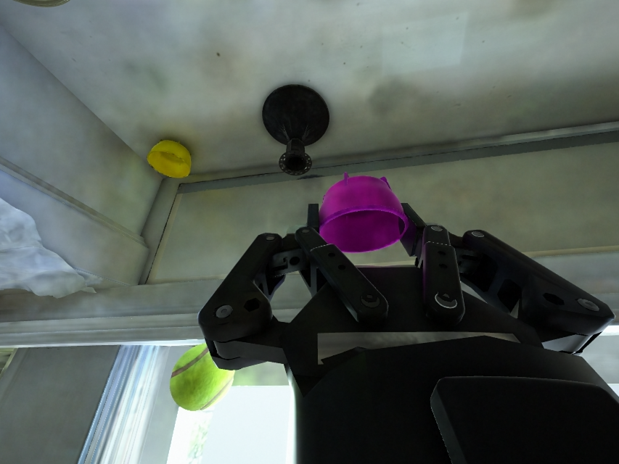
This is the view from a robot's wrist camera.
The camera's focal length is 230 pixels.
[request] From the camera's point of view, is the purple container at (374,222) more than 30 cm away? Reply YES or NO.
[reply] NO
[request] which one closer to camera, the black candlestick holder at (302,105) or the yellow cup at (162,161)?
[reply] black candlestick holder
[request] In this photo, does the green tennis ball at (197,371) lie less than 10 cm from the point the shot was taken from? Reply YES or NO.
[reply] NO
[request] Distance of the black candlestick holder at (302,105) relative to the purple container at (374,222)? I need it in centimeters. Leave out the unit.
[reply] 21.3
